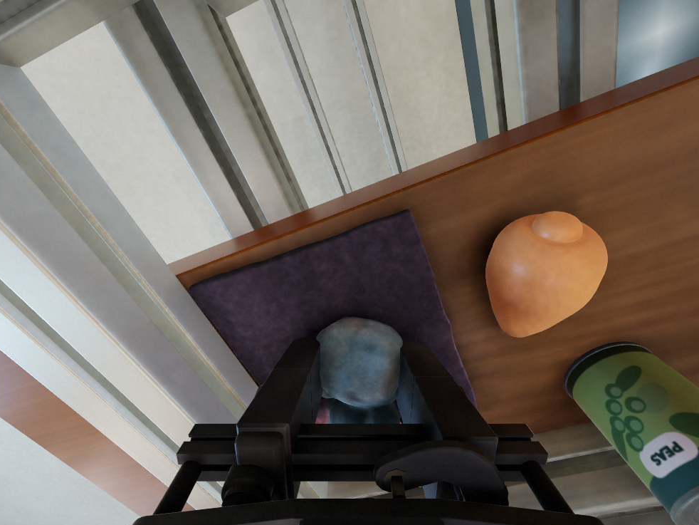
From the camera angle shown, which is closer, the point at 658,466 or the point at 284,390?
the point at 284,390

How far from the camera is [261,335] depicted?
12.5 cm

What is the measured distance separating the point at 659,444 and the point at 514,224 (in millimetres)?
101

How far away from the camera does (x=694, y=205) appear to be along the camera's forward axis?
0.355ft

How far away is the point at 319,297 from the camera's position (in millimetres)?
116

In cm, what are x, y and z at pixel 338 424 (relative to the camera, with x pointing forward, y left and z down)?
(8.1, 0.3, 4.8)

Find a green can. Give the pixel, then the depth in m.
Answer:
[675, 466], 0.100 m

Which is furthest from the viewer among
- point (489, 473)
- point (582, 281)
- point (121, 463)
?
point (121, 463)

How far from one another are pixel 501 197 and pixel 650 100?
0.172 ft

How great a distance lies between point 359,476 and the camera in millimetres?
74

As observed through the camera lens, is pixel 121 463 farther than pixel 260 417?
Yes

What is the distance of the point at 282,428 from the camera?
0.07 meters

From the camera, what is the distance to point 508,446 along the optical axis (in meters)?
0.07

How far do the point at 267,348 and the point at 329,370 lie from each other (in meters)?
0.04

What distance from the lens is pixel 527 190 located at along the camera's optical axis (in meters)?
0.10

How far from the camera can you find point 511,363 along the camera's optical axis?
144 mm

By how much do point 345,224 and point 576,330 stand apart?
0.404ft

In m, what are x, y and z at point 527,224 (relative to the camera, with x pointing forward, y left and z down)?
(0.093, -0.059, -0.013)
